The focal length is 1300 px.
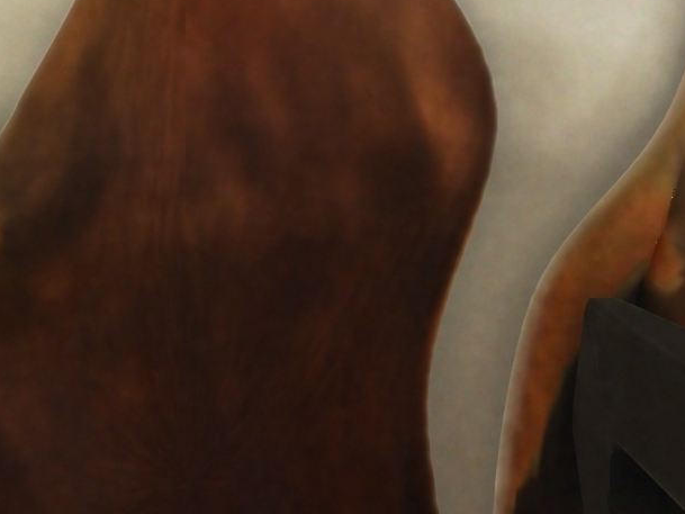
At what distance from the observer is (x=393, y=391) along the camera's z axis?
0.131 meters

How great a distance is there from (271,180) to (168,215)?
1.1 centimetres

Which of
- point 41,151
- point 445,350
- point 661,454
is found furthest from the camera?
point 445,350

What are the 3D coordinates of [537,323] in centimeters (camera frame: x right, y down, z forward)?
(2.0, 0.7, 13.5)

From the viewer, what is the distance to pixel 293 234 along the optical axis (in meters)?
0.129

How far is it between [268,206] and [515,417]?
3.4 centimetres

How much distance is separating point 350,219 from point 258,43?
2.0 cm

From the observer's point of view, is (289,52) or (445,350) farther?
(445,350)

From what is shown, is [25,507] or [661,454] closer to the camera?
[661,454]

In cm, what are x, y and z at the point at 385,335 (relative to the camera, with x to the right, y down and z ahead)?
(0.4, 0.8, 13.1)

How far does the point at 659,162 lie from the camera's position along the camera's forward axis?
0.133 metres

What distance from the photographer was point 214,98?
128mm

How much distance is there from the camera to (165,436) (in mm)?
128

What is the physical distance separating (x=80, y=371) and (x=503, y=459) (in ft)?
0.149

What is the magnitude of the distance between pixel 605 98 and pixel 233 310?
53 millimetres

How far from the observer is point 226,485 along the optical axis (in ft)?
0.421

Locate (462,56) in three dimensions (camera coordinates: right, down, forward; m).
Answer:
(0.012, -0.020, 0.132)

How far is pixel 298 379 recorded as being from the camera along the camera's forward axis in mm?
129

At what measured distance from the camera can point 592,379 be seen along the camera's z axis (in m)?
0.113

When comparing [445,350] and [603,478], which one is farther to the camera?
[445,350]

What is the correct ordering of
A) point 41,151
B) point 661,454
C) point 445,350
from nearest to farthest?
point 661,454, point 41,151, point 445,350

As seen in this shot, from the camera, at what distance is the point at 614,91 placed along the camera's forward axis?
15.2 cm
